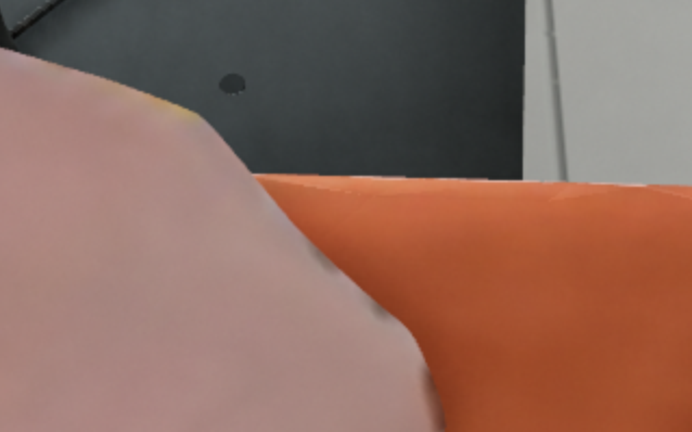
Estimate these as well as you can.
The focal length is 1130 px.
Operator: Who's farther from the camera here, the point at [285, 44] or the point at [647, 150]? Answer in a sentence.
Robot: Depth comparison of the point at [285, 44] and the point at [647, 150]: the farther is the point at [647, 150].
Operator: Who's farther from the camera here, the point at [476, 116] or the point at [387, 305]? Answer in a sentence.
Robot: Depth comparison of the point at [476, 116] and the point at [387, 305]: the farther is the point at [476, 116].
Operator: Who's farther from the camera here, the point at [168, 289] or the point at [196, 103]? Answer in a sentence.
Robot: Depth comparison of the point at [168, 289] and the point at [196, 103]: the farther is the point at [196, 103].
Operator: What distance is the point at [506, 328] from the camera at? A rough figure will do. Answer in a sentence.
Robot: In this image, the depth of the point at [506, 328] is roughly 12 cm.
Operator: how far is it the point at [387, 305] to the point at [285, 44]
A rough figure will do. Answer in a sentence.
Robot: A string stretched from the point at [387, 305] to the point at [285, 44] would measure 48 cm.
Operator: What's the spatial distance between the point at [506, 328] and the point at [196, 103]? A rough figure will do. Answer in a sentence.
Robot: The point at [196, 103] lies at a distance from the point at [506, 328] of about 47 cm.
